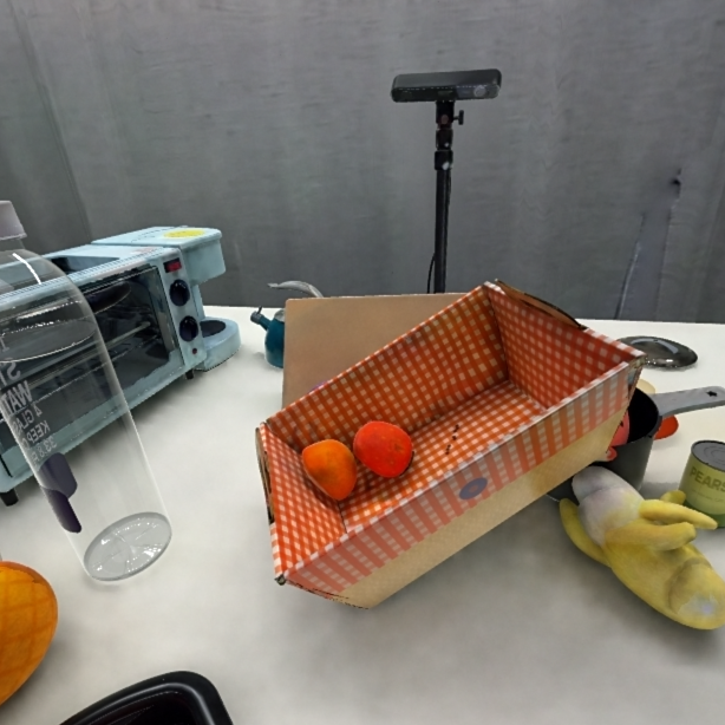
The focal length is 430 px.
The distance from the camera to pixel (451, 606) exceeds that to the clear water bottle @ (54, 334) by 2.0 inches.
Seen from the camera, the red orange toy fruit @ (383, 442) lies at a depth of 14.9 inches.
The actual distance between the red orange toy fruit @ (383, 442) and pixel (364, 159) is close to 41.4 inches.
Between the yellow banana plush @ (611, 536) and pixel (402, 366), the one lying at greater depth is pixel (402, 366).
